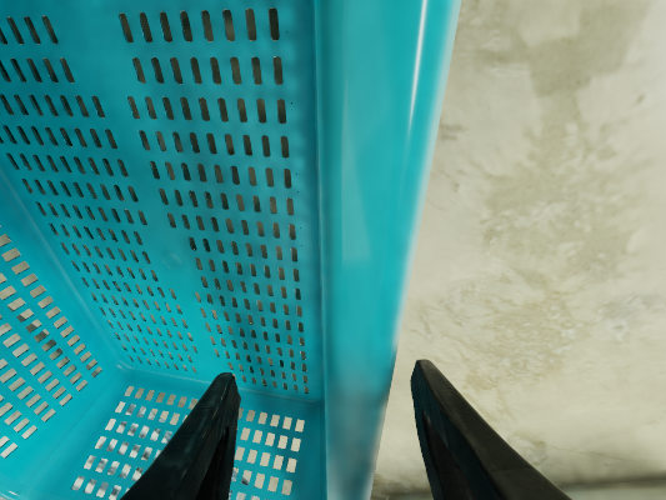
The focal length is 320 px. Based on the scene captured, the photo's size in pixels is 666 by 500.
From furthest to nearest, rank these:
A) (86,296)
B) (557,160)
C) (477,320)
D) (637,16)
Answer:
(86,296)
(477,320)
(557,160)
(637,16)

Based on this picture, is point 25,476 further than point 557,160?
Yes

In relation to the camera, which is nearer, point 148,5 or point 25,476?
point 148,5

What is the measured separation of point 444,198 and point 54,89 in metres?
0.189

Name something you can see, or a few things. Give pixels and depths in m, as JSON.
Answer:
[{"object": "teal plastic basket", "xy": [344, 134], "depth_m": 0.035}]

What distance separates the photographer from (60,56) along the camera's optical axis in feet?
0.451

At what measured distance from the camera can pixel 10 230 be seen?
194 millimetres

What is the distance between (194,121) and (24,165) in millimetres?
116

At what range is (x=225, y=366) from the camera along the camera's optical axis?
261 millimetres

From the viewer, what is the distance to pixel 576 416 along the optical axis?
0.738 ft

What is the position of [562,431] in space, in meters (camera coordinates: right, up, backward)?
(0.163, -0.129, -0.237)

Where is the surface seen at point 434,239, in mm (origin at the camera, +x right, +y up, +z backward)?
(50, 5, -164)

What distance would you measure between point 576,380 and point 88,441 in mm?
360

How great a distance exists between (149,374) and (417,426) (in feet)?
0.915

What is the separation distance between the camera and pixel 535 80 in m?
0.119

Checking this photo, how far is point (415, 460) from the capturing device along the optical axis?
0.303 metres

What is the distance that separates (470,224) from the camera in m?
0.156

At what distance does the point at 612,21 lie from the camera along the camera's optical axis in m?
0.107
